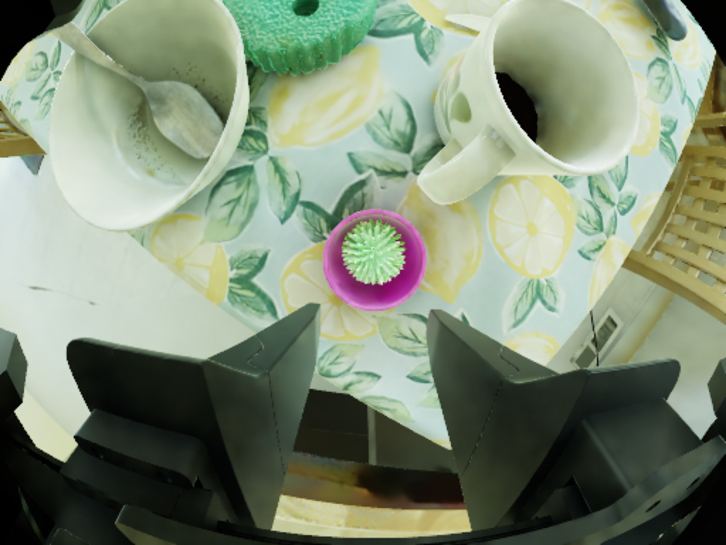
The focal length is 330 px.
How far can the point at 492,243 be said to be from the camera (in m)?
0.215

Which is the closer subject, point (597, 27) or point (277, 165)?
point (597, 27)

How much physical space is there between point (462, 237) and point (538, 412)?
17.8 centimetres

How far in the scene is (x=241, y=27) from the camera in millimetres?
143

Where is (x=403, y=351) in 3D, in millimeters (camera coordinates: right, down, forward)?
(30, 58, 235)

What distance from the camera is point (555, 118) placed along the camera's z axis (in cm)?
16.9

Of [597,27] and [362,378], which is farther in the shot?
[362,378]

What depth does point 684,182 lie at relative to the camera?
43.0 cm

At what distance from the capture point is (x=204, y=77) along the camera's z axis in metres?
0.176

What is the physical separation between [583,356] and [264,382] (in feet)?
4.616

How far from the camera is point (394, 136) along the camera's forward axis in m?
0.197

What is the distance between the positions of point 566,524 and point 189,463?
51mm

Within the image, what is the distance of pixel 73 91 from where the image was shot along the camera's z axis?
130mm

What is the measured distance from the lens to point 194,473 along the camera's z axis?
0.037 meters

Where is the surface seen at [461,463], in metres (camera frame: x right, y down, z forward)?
(0.026, 0.051, 0.074)

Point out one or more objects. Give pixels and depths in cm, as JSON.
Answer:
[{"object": "spoon", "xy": [203, 128], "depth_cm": 18.0}, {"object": "chair", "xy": [711, 295], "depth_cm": 30.4}, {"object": "green spiky ball", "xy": [370, 261], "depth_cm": 18.2}, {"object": "white mug", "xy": [496, 105], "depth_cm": 10.4}, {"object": "white plastic knife", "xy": [471, 23], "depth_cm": 17.2}]

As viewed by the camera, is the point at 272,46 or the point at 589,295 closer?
the point at 272,46

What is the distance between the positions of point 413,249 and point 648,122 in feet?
0.821
